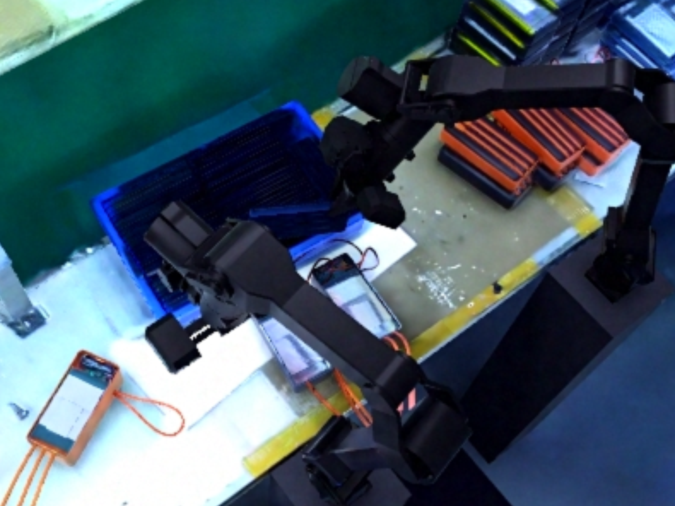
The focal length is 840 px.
(1) Please report the distance between the lens and the blue tray at [103, 221].
Solution: Close to 124 cm.
(2) Please report the distance between the lens and the point at [621, 424].
Solution: Close to 202 cm.
(3) Please report the distance between the lens and the point at [580, 123].
Solution: Close to 140 cm.
(4) Please report the distance between the lens and the point at [414, 503].
Solution: Close to 188 cm.
(5) Please report the distance between the lens and the point at [31, 113].
Solution: Close to 141 cm.
(6) Please report the distance between the lens and the point at [74, 253].
Solution: Close to 128 cm.
(7) Tell me the distance from the camera to the point at [299, 258].
Solution: 130 cm, roughly.
(8) I'd like the distance from the camera to the point at [547, 402].
Solution: Roughly 156 cm.
